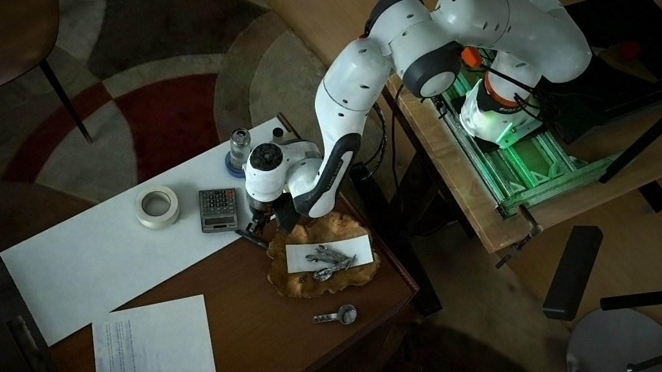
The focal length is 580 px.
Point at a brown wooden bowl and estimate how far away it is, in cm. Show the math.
Location: (302, 283)
Endpoints: (271, 268), (372, 241)
Span in pixels = √((372 - 271)² + (268 - 241)²) = 105 px
Physical span ≈ 29.3 cm
Depth = focal length · physical span / span in pixels = 580 · 29.3 / 105 = 161.8 cm
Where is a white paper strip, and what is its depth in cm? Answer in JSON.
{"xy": [363, 255], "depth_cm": 161.5}
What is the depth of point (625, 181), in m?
1.52
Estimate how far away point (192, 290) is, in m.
1.53
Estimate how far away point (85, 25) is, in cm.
241.2
